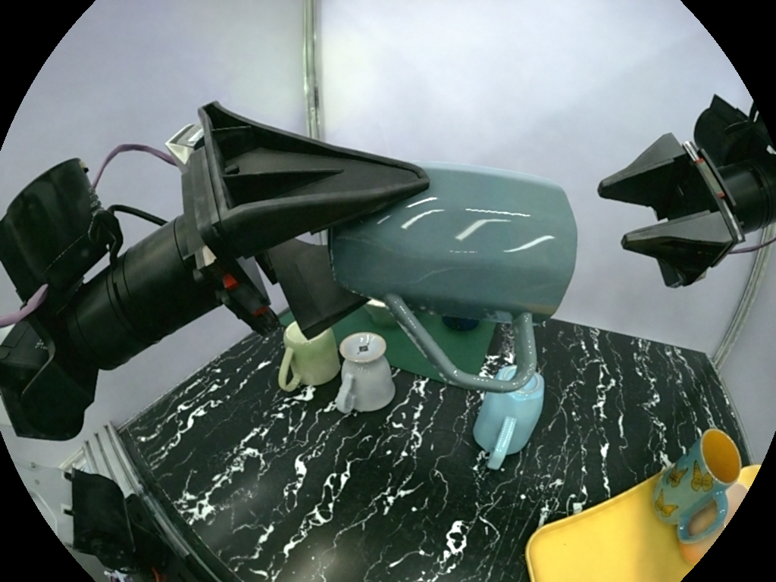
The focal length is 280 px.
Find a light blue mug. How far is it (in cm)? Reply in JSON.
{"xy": [511, 423], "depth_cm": 28.3}
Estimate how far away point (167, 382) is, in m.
0.455
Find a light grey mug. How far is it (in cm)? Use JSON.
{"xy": [361, 384], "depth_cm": 38.9}
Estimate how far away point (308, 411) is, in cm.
40.7
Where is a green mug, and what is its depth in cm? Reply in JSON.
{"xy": [311, 367], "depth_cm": 43.6}
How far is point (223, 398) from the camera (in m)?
0.418
